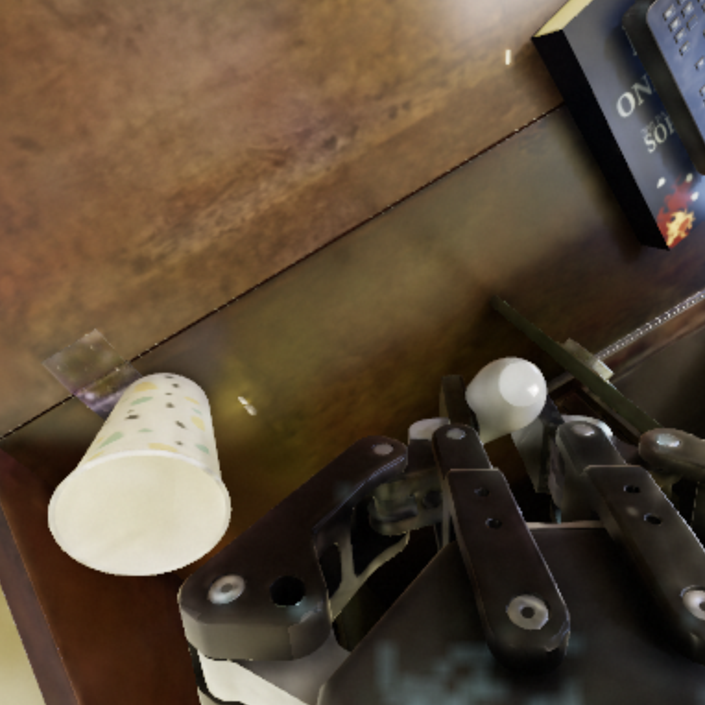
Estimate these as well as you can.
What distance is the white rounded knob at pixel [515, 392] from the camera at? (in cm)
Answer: That's 11.8cm.
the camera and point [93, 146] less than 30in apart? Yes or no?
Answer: Yes
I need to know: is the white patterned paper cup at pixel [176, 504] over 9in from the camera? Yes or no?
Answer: Yes
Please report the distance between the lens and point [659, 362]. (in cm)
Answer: Its depth is about 46.0cm.
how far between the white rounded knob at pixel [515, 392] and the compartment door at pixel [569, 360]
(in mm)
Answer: I'd say 204mm.
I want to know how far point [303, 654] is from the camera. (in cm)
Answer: Somewhere near 7.7cm.
